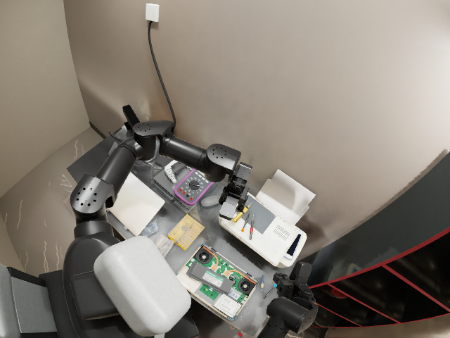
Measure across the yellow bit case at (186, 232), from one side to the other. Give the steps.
Real size: about 11.4 cm
Edge pixels: (176, 224), (194, 239)
Size in the image = sqrt((194 - 176)^2 + (239 - 224)^2) = 23 px
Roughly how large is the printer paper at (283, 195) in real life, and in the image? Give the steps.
Real size: about 21.0 cm
Edge pixels: (267, 184), (303, 209)
Size in the image = sqrt((303 - 267)^2 + (209 - 184)^2) = 44 px
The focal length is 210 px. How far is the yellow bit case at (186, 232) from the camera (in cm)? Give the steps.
Distance = focal length * real size / size in the image = 210 * 11.4 / 23 = 104.1 cm
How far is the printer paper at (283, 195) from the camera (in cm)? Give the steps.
Distance = focal length * real size / size in the image = 210 * 21.0 / 44 = 100.2 cm
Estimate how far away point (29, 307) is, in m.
0.210
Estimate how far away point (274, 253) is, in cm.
90.2
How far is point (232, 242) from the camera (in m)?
1.024
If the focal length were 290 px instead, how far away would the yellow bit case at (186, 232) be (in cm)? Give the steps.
Distance = focal length * real size / size in the image = 290 * 11.4 / 23 = 143.7 cm
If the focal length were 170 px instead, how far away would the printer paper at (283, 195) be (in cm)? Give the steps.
Distance = focal length * real size / size in the image = 170 * 21.0 / 44 = 81.1 cm
